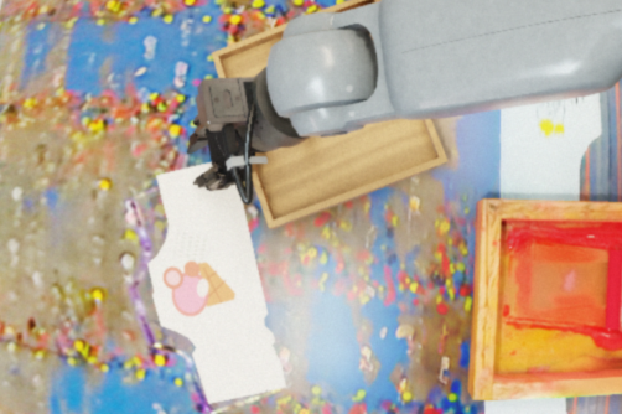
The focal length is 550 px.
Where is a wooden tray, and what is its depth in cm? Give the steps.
Position in the image: (296, 215)
Edges: (268, 226), (447, 159)
Span in pixels = sqrt((447 - 268)**2 + (226 - 159)**2) = 191 px
Physical span ~ 23.0 cm
Distance = focal length * physical span / span in pixels = 550 * 23.0 / 191 = 66.2 cm
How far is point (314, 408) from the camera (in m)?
0.646
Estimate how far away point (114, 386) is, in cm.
65.4
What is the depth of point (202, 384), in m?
0.652
